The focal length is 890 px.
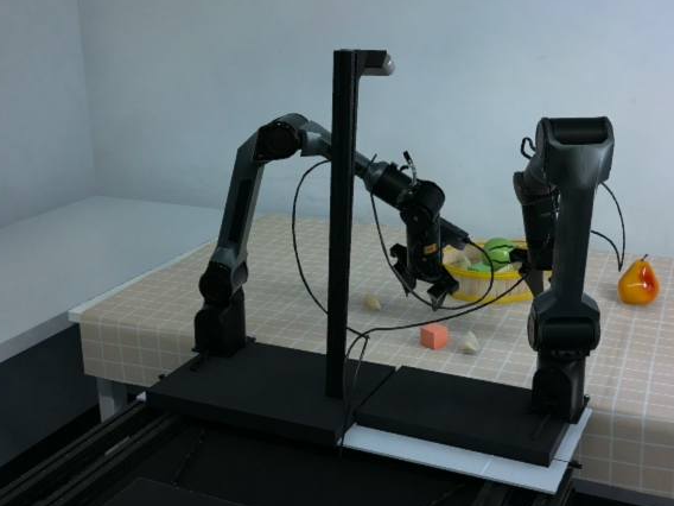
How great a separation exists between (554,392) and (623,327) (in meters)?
0.443

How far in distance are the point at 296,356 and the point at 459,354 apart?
0.290 m

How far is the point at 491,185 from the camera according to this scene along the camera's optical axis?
2.212m

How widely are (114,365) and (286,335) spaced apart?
0.381m

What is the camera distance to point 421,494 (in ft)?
4.052

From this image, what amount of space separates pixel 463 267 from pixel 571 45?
584 millimetres

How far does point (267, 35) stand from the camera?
93.01 inches

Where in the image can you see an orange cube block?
[430, 334]

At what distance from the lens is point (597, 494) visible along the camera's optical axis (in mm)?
2329

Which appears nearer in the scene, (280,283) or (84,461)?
(84,461)

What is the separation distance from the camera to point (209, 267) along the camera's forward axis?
1.526 meters

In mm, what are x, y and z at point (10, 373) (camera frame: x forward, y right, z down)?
(2534, -919, 338)

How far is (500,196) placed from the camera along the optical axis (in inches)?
87.04

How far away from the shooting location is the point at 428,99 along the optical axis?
2219mm

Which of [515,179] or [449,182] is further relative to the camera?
[449,182]

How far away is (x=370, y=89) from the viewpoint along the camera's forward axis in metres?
2.279

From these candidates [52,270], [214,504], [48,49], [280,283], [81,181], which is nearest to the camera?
[214,504]

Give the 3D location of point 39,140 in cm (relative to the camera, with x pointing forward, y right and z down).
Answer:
(253.1, -83.7, -31.6)
